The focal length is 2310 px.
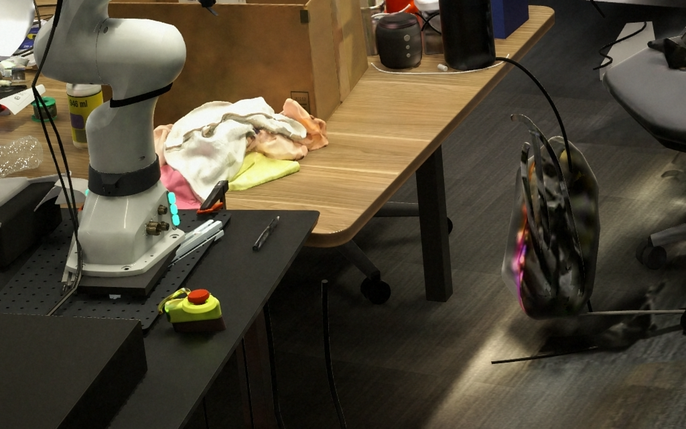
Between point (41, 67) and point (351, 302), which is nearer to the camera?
point (41, 67)

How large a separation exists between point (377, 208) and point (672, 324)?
1.167m

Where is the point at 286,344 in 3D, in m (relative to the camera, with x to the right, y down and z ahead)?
(-0.127, 0.293, 5.211)

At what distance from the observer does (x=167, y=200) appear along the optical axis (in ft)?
12.713

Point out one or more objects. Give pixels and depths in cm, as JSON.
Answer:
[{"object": "emergency stop box", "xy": [191, 307], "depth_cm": 360.5}, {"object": "clear plastic bottle", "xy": [23, 149], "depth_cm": 443.6}, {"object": "peach cloth", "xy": [280, 148], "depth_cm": 436.1}, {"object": "white cloth", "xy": [208, 139], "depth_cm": 428.2}, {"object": "small round black speaker", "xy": [393, 29], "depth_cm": 475.8}]

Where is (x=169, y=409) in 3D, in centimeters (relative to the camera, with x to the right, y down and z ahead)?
(-25.8, 28.9, 343.4)

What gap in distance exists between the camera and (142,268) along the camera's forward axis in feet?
12.402

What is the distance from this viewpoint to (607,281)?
5.360 metres

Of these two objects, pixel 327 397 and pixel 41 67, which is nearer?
pixel 41 67

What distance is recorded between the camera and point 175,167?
13.930 feet

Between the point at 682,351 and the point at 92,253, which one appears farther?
the point at 682,351

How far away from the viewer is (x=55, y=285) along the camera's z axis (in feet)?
12.567

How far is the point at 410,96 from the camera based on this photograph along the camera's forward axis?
4.652 metres

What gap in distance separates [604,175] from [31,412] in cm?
289.9

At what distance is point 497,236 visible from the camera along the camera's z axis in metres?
5.642

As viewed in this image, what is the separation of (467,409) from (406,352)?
30.7cm

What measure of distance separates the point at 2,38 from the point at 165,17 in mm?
645

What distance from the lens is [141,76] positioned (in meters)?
3.727
